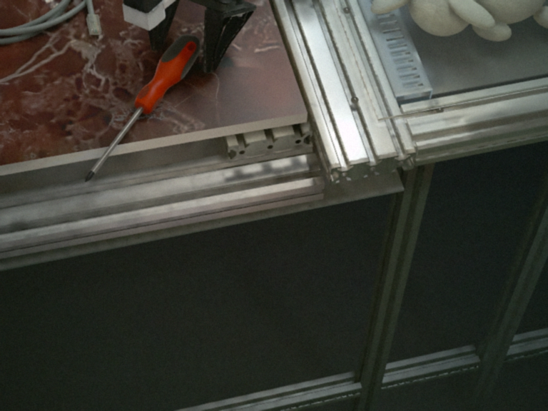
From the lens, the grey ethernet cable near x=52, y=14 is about 132cm away.
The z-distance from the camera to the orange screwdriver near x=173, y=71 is 127cm.
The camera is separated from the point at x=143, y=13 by 118cm.
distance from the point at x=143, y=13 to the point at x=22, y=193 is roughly 23cm
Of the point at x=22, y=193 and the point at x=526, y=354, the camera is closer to the point at x=22, y=193.
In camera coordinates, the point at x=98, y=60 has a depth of 130cm.
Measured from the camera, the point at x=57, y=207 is 125cm away.
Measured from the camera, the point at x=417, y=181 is 135cm away.
